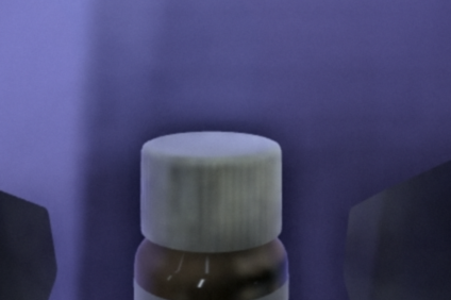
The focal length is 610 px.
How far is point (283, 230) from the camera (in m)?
0.106
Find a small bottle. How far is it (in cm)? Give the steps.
Position in the image: (210, 277)
Opposite edges: (144, 236), (277, 236)
Span in pixels = 277 - 144 = 133 px
True span: about 1.9 cm
Depth = focal length * true span / span in pixels = 610 * 1.9 / 133 = 8.7 cm
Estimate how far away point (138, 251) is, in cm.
9.2
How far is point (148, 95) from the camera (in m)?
0.102
